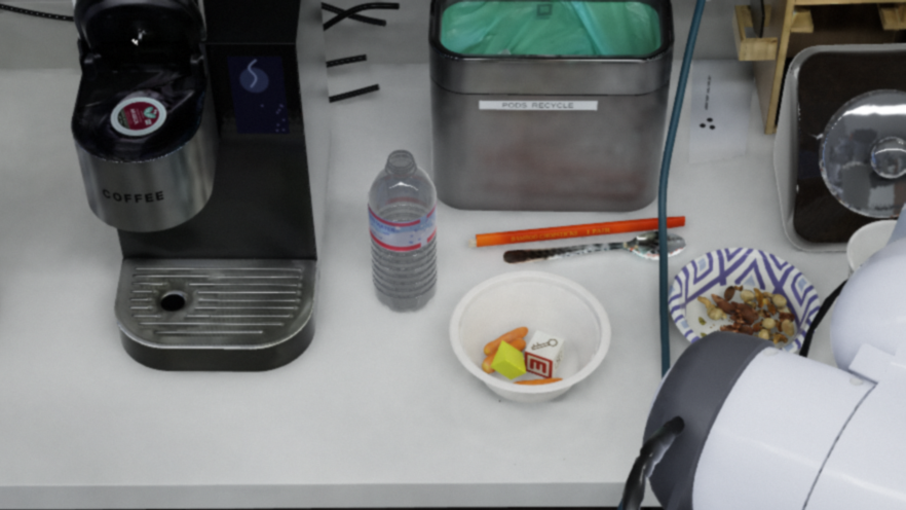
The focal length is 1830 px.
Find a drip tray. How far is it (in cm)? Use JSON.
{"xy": [149, 305], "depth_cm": 184.1}
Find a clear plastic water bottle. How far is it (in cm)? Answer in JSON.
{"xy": [401, 196], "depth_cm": 175.2}
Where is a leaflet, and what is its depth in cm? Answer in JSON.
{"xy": [727, 99], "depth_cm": 206.8}
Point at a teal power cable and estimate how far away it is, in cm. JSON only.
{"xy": [666, 366], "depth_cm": 177.6}
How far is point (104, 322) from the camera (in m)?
1.881
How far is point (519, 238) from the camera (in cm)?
192.3
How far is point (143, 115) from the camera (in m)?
1.651
